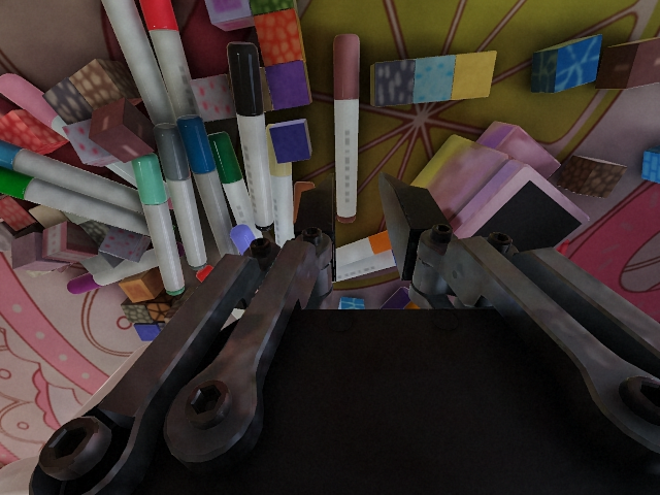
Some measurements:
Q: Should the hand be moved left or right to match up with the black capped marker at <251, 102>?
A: From the hand's current position, the black capped marker at <251, 102> is to the left.
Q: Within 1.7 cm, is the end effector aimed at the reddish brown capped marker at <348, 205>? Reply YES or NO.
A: NO
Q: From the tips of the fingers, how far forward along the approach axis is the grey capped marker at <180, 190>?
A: In the gripper's forward direction, the gap from the tips to the grey capped marker at <180, 190> measures 2.8 cm.
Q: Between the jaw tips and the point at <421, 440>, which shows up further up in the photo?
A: In the photo, the jaw tips appear further up.
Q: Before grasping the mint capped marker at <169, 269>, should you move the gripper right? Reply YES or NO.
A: NO
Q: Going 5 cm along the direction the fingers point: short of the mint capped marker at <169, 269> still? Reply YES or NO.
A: NO
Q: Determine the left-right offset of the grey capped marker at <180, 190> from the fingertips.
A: Relative to the jaws, the side-to-side position of the grey capped marker at <180, 190> is 10.3 cm left.
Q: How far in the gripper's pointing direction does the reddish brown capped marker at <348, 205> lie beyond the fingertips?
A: For the fingertips to be even with the reddish brown capped marker at <348, 205>, the arm must advance 3.5 cm.
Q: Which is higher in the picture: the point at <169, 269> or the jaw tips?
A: In the picture, the jaw tips appear higher than the point at <169, 269>.
